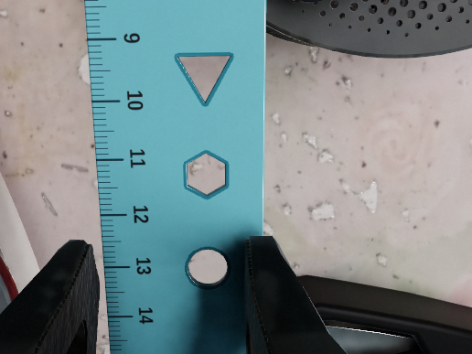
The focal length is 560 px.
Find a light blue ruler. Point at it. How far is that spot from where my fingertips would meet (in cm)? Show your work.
Where the fingertips would meet: pixel (182, 257), depth ≈ 10.2 cm
Light blue ruler: pixel (143, 81), depth ≈ 9.4 cm
Ahead = object depth - fingertip depth = 9.4 - 10.2 = -0.8 cm
Right of the fingertips ≈ -0.6 cm
Down from the fingertips ≈ -3.0 cm
Straight-line distance = √(ahead² + right² + down²) = √((-0.8)² + (-0.6)² + (-3.0)²) = 3.2 cm
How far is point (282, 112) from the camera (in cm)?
26.3
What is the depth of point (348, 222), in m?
0.282
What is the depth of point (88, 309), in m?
0.095
